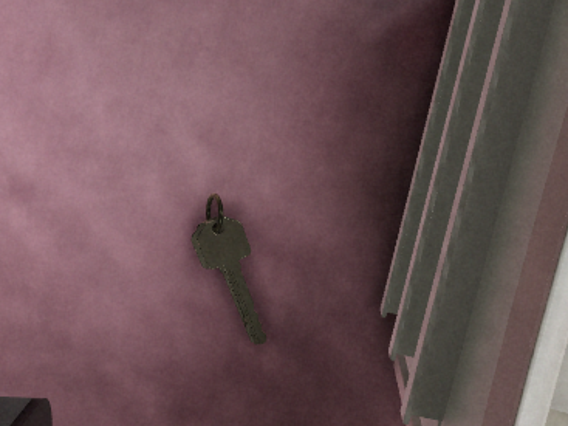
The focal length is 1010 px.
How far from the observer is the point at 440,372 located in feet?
1.046

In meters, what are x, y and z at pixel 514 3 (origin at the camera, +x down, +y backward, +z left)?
(-0.060, -0.288, -0.066)

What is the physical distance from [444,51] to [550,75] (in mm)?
134

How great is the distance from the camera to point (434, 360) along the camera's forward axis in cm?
31.8

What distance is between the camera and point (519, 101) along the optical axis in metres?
0.302

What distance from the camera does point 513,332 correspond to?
9.22 inches

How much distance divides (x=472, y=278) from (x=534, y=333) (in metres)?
0.105

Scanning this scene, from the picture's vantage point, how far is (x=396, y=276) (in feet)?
1.428

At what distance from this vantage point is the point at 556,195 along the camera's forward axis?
22.3 cm

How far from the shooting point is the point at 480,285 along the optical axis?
0.311 m

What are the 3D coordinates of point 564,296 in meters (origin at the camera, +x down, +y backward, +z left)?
(0.017, -0.203, -0.057)

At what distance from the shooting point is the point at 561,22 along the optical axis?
283 millimetres

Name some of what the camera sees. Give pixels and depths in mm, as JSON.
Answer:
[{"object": "keys", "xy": [209, 242], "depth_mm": 429}]
